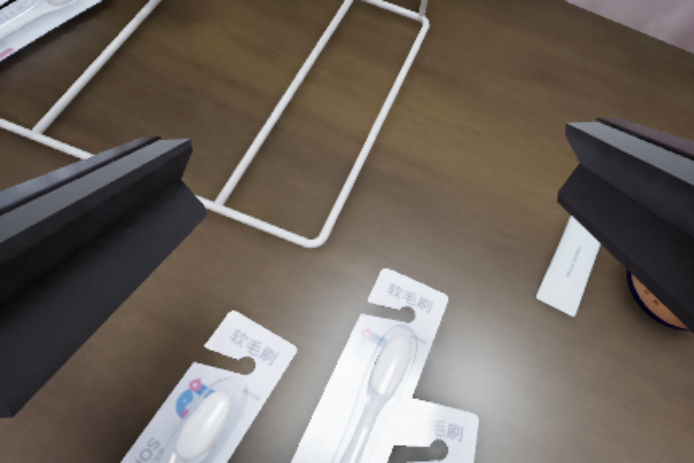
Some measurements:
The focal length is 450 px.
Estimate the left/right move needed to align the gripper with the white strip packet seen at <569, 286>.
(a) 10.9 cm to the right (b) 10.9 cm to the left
a
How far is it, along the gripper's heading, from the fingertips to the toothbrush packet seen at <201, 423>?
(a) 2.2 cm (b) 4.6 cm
a
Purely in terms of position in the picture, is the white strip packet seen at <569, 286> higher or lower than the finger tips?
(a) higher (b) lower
b
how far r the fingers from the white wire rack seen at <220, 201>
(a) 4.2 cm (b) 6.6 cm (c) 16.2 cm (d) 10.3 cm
c
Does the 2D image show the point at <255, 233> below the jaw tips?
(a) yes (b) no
a
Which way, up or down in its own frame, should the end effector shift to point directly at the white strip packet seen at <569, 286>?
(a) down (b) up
a
